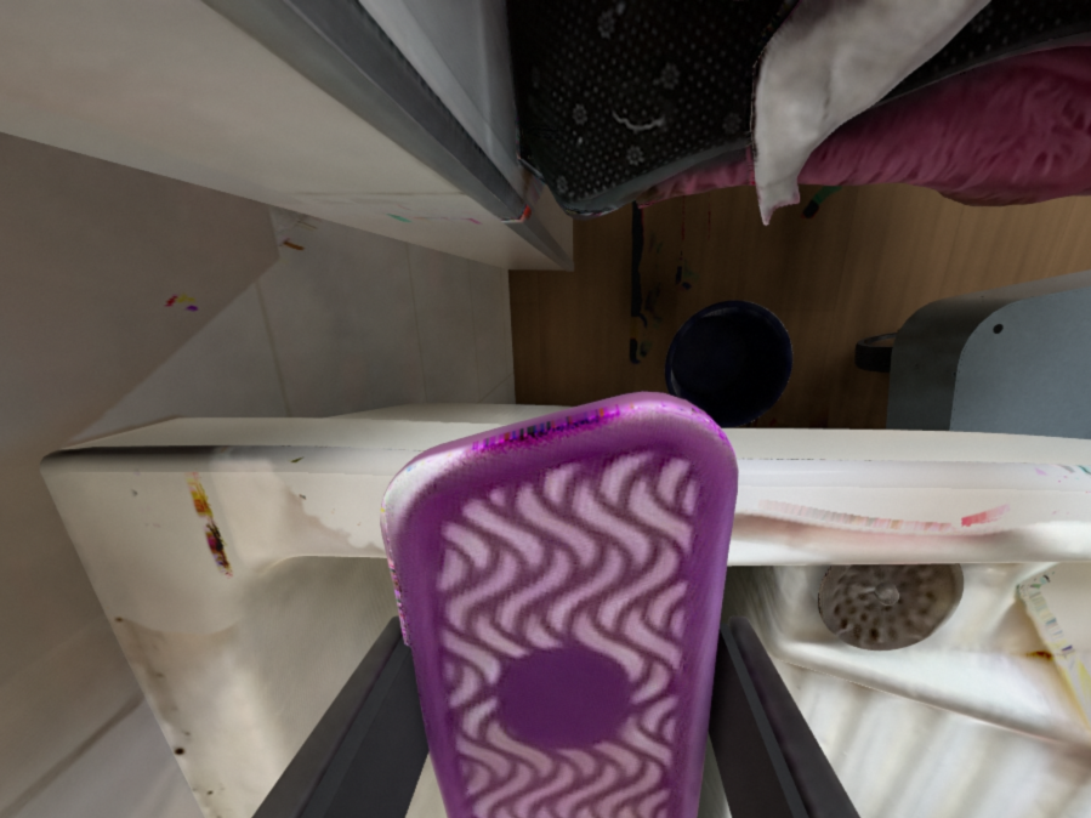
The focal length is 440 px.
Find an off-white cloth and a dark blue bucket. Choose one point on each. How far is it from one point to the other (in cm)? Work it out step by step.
Off-white cloth: pixel (805, 69), depth ≈ 18.6 cm
Dark blue bucket: pixel (702, 363), depth ≈ 92.3 cm
Difference in the image plane ≈ 15.1 cm
Depth difference = 92.3 − 18.6 = 73.7 cm
Straight-line distance = √(difference in the image plane² + depth difference²) = √(15.1² + 73.7²) = 75.2 cm
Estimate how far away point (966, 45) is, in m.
0.20
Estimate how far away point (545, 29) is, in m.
0.24
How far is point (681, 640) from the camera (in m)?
0.09
